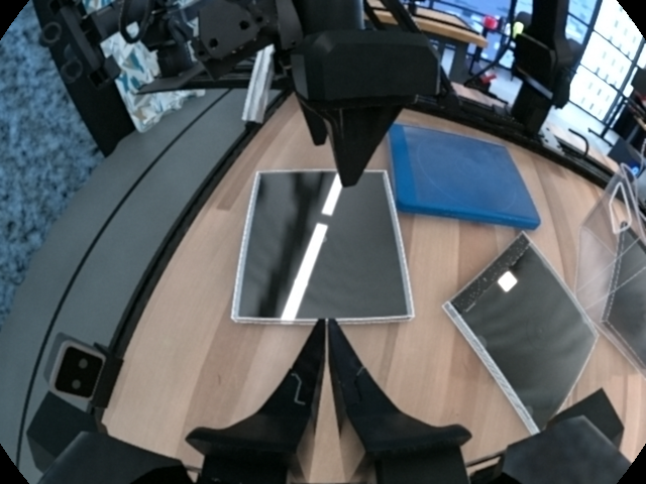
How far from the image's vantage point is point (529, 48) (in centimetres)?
19.1

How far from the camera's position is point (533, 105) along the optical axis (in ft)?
0.82

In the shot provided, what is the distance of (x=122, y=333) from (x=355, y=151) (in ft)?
0.75

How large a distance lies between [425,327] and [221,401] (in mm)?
152

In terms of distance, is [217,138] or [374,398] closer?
[374,398]

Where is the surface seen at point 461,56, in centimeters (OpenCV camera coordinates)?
(72.8, -97.1, 99.9)

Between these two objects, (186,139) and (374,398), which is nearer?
(374,398)

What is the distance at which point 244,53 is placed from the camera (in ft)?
0.39

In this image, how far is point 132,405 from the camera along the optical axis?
133 mm

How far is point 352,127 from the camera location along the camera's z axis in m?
0.14

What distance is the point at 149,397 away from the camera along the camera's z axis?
0.455ft

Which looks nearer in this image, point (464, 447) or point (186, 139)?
point (464, 447)

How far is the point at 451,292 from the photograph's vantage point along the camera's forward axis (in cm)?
18.7

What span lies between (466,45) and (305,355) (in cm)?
153.9

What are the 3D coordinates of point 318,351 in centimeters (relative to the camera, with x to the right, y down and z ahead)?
(-0.2, 4.1, 9.3)

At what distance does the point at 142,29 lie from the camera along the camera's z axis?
0.10m

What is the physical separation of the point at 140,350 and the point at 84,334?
123.9 cm

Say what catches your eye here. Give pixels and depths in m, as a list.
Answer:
- black jewel case (544,357): 0.141 m
- dark jewel case (351,274): 0.185 m
- blue jewel case (479,187): 0.231 m
